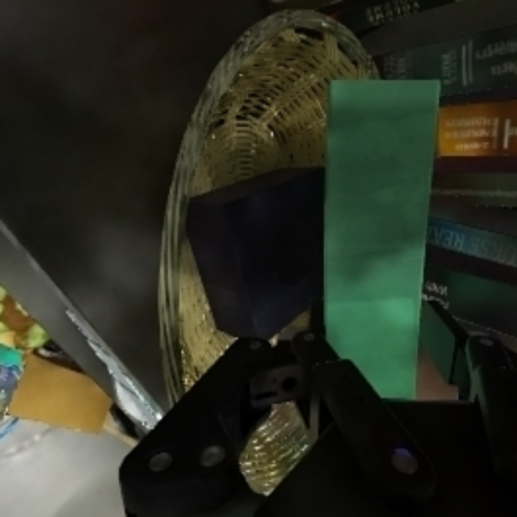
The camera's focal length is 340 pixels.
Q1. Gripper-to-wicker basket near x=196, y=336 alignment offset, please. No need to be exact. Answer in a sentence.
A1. To center the wicker basket near x=196, y=336 on the tool axis, the gripper moves 9 centimetres to the left and 2 centimetres down.

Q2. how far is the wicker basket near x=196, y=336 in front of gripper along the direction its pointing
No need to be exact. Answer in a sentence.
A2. The along-axis distance from the fingertips to the wicker basket near x=196, y=336 works out to 1 centimetre.

